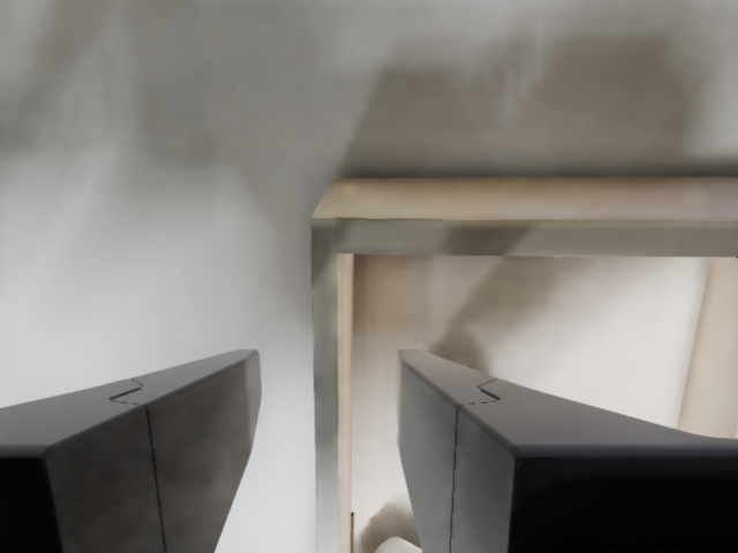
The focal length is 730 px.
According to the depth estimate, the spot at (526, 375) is 176 mm from the camera.
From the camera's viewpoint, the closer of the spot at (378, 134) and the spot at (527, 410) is the spot at (527, 410).
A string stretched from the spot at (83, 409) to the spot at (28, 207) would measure 101 mm.
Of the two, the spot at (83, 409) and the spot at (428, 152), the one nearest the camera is the spot at (83, 409).
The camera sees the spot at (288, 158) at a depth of 160 mm.
